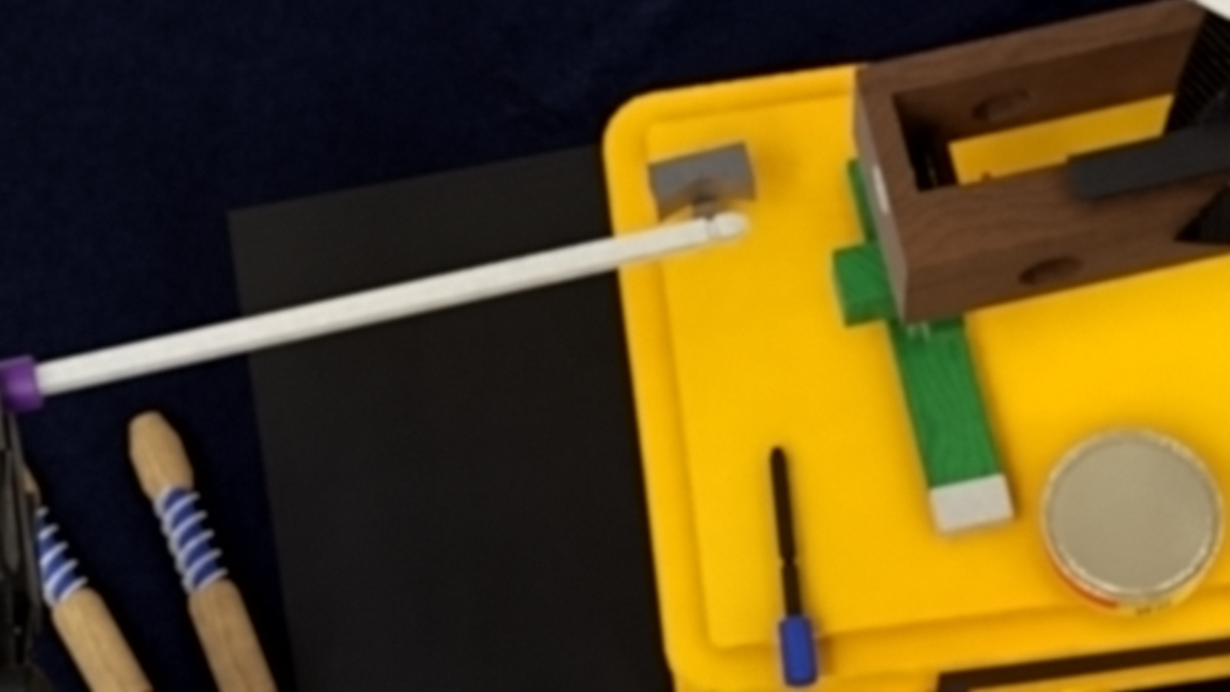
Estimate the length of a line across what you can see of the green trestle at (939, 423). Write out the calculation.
Real size ~ 3.3 cm
Edges: (911, 431), (987, 412)
Size in the image = sqrt((987 - 911)**2 + (431 - 412)**2) = 78 px
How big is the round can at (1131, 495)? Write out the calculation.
Real size ~ 7.8 cm
Edges: (1131, 429), (1131, 616)
Size in the image = 616 - 429 = 187 px
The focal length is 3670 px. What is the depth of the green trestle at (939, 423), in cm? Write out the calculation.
Depth = focal length * real size / size in the image = 3670 * 3.3 / 78 = 155.3 cm
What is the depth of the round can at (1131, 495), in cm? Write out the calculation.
Depth = focal length * real size / size in the image = 3670 * 7.8 / 187 = 153.1 cm
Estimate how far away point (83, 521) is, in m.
1.715
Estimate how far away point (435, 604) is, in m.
1.684
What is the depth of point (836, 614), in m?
1.549
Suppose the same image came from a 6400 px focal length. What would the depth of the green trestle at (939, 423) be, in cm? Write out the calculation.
Depth = focal length * real size / size in the image = 6400 * 3.3 / 78 = 270.8 cm
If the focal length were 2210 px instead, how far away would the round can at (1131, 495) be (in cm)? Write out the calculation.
Depth = focal length * real size / size in the image = 2210 * 7.8 / 187 = 92.2 cm
